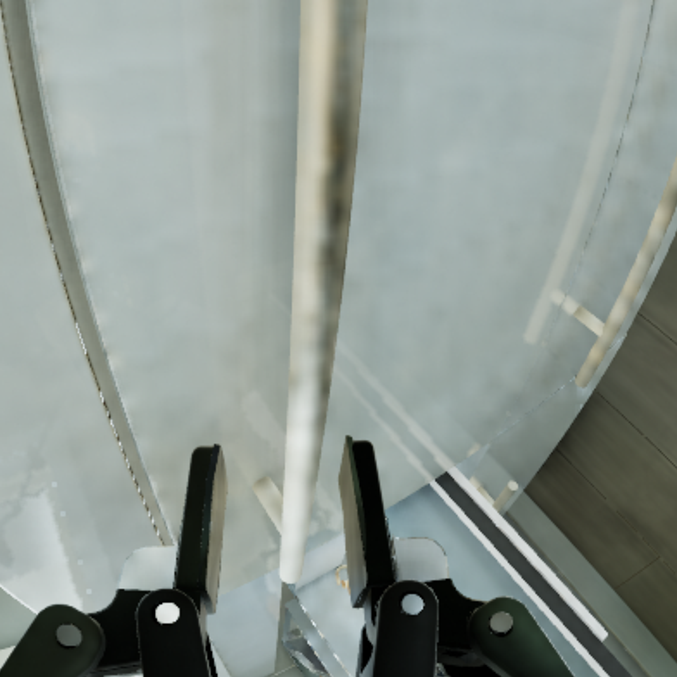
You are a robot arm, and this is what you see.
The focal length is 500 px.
What's the z-distance of the surface at (114, 360) from the camera?
(A) 18.2 cm
(B) 11.2 cm
Answer: (B)
In this image, which is closer: the surface at (12, 506) or the surface at (415, 366)?
(A) the surface at (415, 366)
(B) the surface at (12, 506)
Answer: (B)
Say the depth of the surface at (310, 259).
(A) 16.5 cm
(B) 8.8 cm
(C) 31.0 cm
(D) 58.3 cm
Answer: (B)
Compute the depth of the surface at (442, 562) in camera coordinates.
(A) 9.8 cm
(B) 21.4 cm
(C) 4.5 cm
Answer: (A)
Give the depth of the surface at (109, 544) relative to the camera.
(A) 16.3 cm
(B) 34.8 cm
(C) 74.4 cm
Answer: (A)
Give me the range from the camera to the surface at (240, 44).
(A) 8.2 cm
(B) 16.9 cm
Answer: (A)
How far is the surface at (442, 562) away from the surface at (240, 44)?
(A) 11.3 cm
(B) 20.4 cm
Answer: (A)
